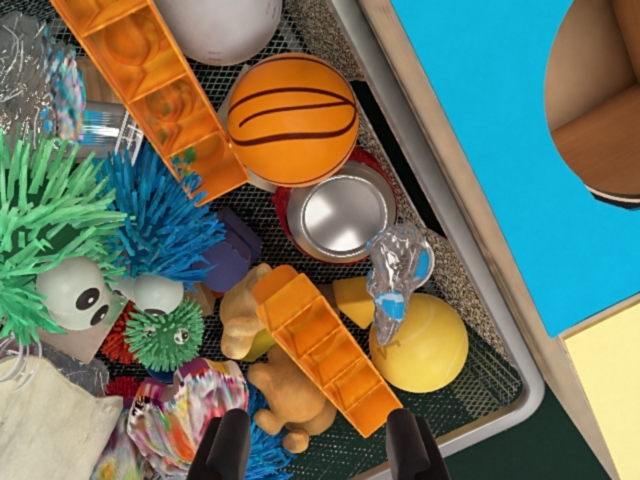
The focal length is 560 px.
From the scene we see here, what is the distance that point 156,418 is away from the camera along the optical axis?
0.967ft

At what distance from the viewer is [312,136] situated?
0.231m

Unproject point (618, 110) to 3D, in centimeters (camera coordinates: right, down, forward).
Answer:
(15.7, -6.8, 29.4)

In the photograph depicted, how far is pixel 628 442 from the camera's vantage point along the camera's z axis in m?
0.221

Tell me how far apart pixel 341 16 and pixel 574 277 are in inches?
5.16

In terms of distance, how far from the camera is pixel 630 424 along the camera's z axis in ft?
0.714

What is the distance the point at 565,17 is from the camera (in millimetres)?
290

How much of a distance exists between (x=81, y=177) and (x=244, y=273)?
0.098m

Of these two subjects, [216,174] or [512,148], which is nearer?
[512,148]

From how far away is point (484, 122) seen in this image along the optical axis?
0.541ft

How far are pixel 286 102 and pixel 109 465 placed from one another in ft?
0.743

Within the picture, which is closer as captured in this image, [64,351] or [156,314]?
[156,314]

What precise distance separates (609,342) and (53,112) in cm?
23.7

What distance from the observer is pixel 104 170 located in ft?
0.847

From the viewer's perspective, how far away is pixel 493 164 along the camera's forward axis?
17.0 cm

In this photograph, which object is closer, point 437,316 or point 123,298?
point 123,298

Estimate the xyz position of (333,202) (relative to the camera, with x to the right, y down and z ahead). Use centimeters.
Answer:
(0.7, -1.9, 28.7)
